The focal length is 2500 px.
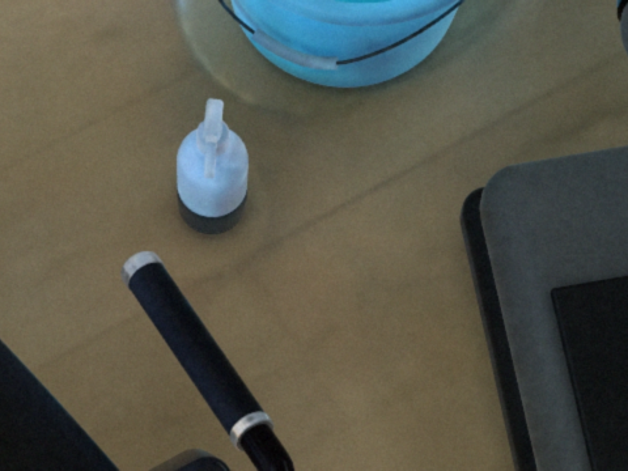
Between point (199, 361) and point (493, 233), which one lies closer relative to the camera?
point (199, 361)

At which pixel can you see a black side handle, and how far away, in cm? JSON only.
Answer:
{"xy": [213, 387], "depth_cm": 185.0}

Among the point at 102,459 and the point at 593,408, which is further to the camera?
the point at 593,408

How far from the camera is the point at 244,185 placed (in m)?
2.427

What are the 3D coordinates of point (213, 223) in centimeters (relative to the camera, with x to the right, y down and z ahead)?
(-9.9, -1.2, 247.4)

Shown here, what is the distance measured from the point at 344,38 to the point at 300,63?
0.211 feet

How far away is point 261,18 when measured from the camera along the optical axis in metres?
2.460

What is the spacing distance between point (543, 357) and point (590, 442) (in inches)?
3.61

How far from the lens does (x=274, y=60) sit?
2557mm

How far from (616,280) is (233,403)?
57.7 centimetres

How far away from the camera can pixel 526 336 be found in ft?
7.541

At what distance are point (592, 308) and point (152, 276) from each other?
53.3cm

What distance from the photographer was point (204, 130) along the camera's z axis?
2.291 meters

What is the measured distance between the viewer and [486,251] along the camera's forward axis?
240.4 centimetres

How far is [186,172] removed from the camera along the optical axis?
2386 millimetres

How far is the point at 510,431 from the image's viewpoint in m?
2.365

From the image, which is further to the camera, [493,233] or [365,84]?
[365,84]

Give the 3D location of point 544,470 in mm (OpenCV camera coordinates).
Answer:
(209, 213, 2272)
